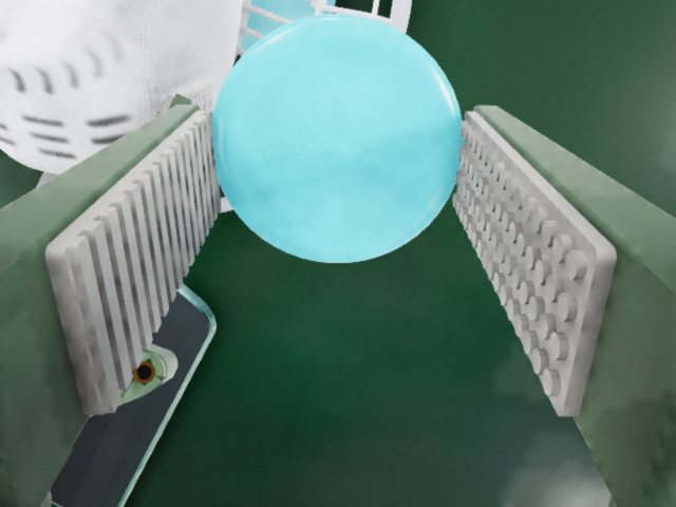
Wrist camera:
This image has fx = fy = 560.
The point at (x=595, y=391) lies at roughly 61 mm from the camera.
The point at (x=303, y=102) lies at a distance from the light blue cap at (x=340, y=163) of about 14 mm.
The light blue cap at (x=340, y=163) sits 115 mm from the camera.
